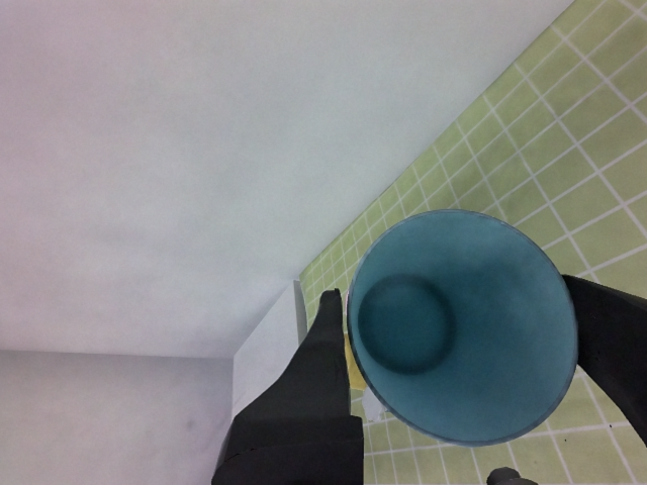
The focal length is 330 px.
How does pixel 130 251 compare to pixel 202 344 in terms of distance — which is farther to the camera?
pixel 202 344

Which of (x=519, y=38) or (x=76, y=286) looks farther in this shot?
(x=76, y=286)

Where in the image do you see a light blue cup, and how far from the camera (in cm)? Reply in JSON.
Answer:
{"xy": [489, 364], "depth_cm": 14.3}

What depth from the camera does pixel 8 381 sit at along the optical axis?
1248 mm

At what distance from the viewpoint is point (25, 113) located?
43.1cm

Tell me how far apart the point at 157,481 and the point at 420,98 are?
5.198 feet

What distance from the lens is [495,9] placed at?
36.1 cm

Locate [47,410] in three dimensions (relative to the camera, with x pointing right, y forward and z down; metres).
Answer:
(-1.042, 1.249, 0.634)

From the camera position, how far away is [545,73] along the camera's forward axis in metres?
0.372

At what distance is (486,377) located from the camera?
0.453ft

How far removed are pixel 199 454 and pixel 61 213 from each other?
1.218 m

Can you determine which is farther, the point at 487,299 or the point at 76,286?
the point at 76,286

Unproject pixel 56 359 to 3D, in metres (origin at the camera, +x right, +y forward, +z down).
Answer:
(-1.093, 1.354, 0.477)

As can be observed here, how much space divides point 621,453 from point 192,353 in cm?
156.1

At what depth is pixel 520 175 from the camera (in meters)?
0.376

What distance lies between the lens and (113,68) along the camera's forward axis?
1.273 ft

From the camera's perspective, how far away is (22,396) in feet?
4.072

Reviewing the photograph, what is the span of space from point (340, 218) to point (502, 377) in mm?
562
